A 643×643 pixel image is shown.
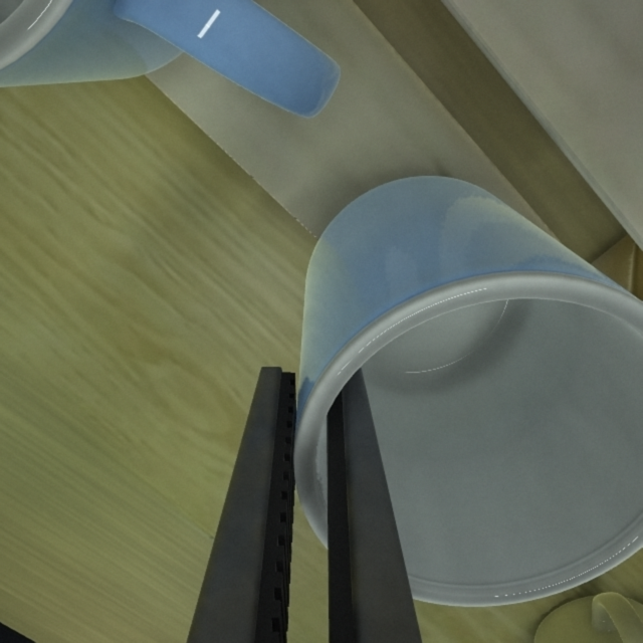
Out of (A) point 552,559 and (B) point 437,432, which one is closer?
(A) point 552,559

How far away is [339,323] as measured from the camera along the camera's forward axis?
105mm

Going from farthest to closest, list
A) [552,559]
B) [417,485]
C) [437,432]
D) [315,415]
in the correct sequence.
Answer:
1. [437,432]
2. [417,485]
3. [552,559]
4. [315,415]

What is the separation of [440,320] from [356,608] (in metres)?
0.13

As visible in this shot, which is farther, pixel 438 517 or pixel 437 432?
pixel 437 432

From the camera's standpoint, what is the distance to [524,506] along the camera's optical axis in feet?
0.45

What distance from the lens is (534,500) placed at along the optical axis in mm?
136

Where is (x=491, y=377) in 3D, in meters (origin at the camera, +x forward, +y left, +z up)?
(0.185, -0.059, -0.019)

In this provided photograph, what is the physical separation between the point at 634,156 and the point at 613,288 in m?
0.06

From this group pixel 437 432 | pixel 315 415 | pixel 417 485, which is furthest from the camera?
pixel 437 432

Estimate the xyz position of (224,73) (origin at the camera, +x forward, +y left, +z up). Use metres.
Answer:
(0.098, 0.018, 0.046)

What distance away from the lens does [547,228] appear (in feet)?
0.64

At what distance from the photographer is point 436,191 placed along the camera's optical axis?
148 millimetres

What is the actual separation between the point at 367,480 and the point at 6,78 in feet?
0.30

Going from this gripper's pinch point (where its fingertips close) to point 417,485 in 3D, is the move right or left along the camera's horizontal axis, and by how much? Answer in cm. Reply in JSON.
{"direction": "right", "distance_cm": 2.9}

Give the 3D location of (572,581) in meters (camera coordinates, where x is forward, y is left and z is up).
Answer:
(0.117, -0.055, -0.057)

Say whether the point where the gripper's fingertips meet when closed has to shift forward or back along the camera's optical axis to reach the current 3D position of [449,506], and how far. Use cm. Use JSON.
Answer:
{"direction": "forward", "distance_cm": 2.3}

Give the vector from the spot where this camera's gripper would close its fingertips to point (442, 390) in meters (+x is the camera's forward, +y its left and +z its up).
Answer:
(0.073, -0.046, -0.004)

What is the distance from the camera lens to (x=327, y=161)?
185 millimetres

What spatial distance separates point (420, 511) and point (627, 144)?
10.4cm

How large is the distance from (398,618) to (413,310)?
45 mm

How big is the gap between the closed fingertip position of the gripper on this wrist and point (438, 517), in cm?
4.9

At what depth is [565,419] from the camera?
145 millimetres

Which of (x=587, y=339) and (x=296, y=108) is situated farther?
(x=587, y=339)

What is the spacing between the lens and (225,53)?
9.5cm

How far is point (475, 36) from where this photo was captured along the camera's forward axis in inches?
4.72
